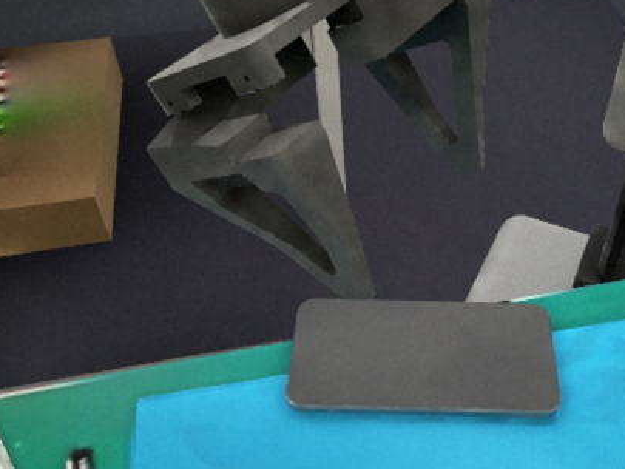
- camera-to-dark grey phone seen at (479, 341) distance: 430 millimetres
- spatial distance the dark grey phone seen at (479, 341) to point (351, 43): 235 millimetres
- range to point (351, 43): 250 millimetres
- point (178, 224) camera range: 1633 millimetres
- range to point (354, 26): 244 millimetres
- point (295, 133) depth value: 226 millimetres
